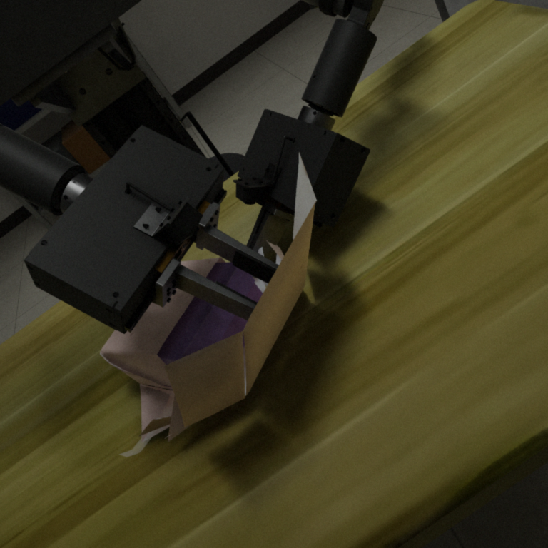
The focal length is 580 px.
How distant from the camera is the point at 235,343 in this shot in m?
0.398

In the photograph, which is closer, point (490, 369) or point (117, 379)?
point (490, 369)

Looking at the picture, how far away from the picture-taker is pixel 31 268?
1.419ft

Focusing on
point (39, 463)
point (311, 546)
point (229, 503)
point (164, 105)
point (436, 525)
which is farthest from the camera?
point (164, 105)

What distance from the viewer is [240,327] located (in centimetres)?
57.1

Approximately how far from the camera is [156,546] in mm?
468

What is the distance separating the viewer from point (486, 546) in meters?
1.044

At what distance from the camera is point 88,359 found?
71.9 centimetres

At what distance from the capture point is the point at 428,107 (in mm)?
705

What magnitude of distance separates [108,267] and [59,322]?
441 mm

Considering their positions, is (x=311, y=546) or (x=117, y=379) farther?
(x=117, y=379)

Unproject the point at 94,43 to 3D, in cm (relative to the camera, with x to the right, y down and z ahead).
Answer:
(-22.4, -28.7, 72.6)

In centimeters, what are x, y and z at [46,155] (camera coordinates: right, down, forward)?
(-18.3, -9.6, 47.0)

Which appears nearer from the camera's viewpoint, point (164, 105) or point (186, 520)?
point (186, 520)

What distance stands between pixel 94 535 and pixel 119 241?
10.51 inches

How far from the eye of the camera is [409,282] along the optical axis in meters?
0.522

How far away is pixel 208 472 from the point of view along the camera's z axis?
0.493 metres

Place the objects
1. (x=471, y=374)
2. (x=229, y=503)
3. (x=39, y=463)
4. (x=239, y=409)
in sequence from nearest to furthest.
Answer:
(x=471, y=374)
(x=229, y=503)
(x=239, y=409)
(x=39, y=463)

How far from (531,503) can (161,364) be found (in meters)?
0.837

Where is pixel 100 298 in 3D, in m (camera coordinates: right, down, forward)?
(-0.125, 0.018, 0.420)

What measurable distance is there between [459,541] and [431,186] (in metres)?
0.773

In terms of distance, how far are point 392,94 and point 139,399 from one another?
502 mm

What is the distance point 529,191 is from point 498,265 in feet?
0.291
